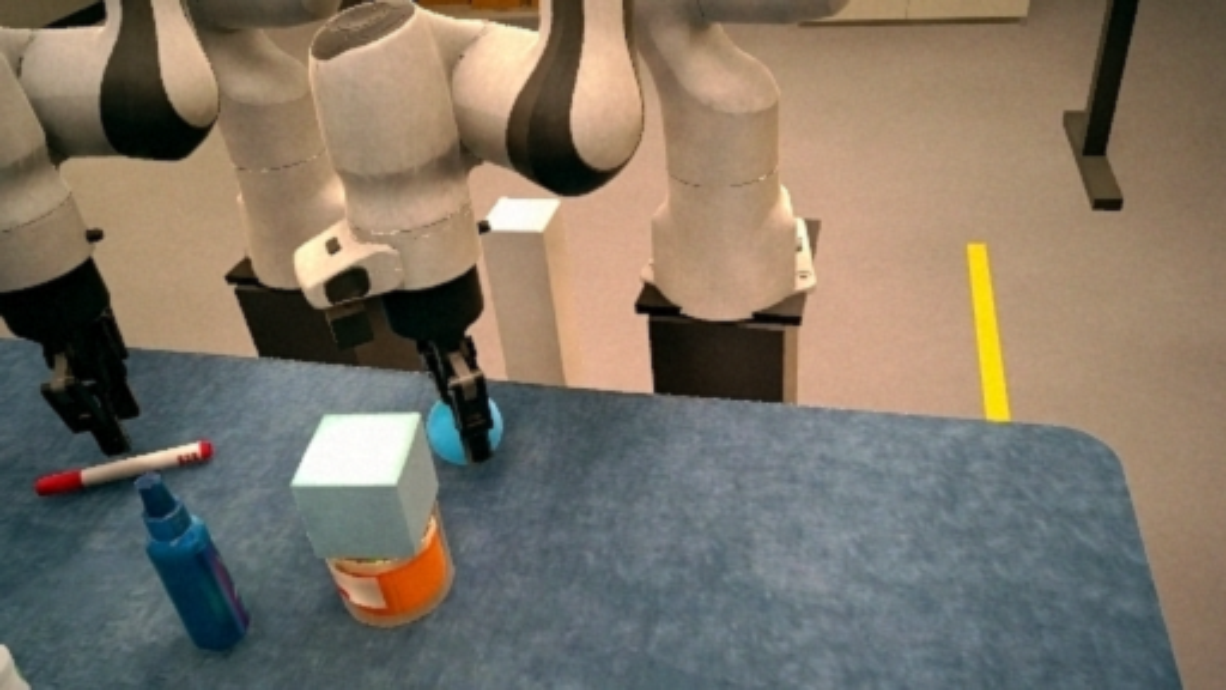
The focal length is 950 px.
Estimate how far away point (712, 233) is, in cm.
91.4
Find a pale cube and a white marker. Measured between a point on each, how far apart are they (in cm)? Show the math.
Pale cube: at (334, 485), depth ≈ 60.9 cm
White marker: at (111, 475), depth ≈ 83.3 cm
Gap in the image plane ≈ 26.3 cm
Depth gap = 83.3 - 60.9 = 22.4 cm
Straight-line distance = sqrt(gap in the image plane^2 + depth gap^2) = sqrt(26.3^2 + 22.4^2) = 34.5 cm
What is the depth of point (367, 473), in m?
0.615
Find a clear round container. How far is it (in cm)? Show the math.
Location: (372, 597)
Opposite edges: (342, 600), (453, 567)
Apparent size = sqrt((453 - 342)^2 + (600 - 567)^2) = 116 px
Actual size ≈ 8.1 cm
Distance from the camera = focal length * actual size / apparent size = 950 * 8.1 / 116 = 66.3 cm
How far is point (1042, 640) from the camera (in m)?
0.622
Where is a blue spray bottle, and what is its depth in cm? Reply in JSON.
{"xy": [219, 595], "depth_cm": 65.2}
